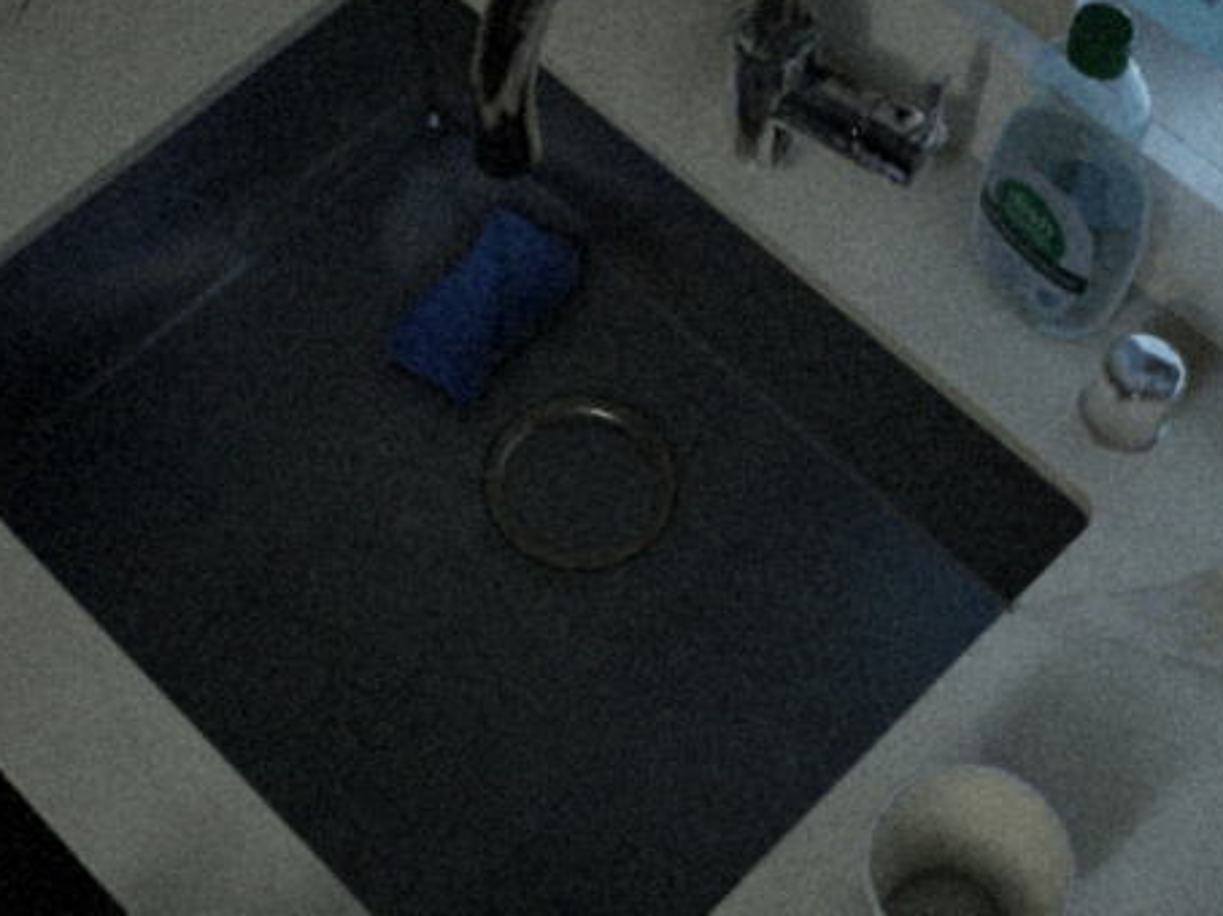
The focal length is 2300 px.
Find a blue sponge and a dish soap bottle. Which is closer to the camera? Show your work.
Blue sponge: at (511, 282), depth ~ 144.9 cm
Dish soap bottle: at (1075, 231), depth ~ 112.2 cm
Depths: 112.2 < 144.9
Closer to the camera: dish soap bottle
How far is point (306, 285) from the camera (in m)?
1.467
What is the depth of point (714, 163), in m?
1.278
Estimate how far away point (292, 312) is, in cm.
145.7
